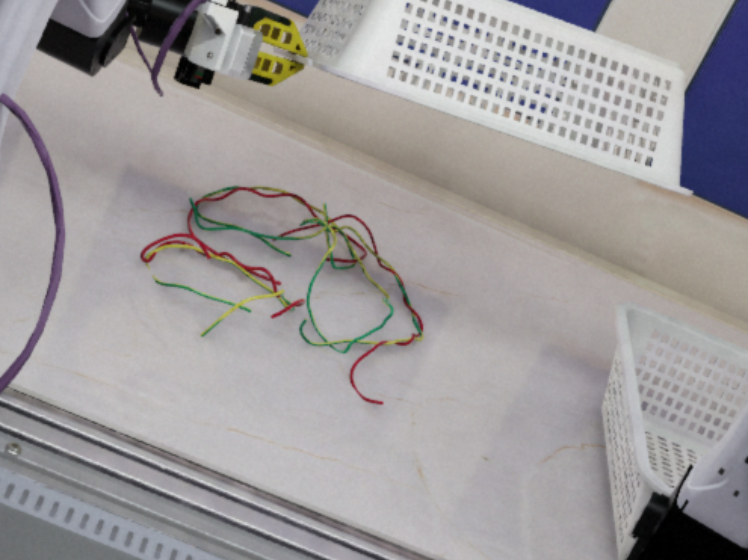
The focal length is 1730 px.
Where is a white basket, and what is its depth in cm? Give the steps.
Position in the image: (378, 18)
Endpoints: (319, 1), (682, 127)
Apparent span = √((682 − 319)² + (127 − 1)²) = 384 px
Real span ≈ 34.1 cm
Distance = focal length × real span / apparent span = 1730 × 34.1 / 384 = 153.6 cm
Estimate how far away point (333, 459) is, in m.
1.402
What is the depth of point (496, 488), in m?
1.478
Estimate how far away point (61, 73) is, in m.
1.840
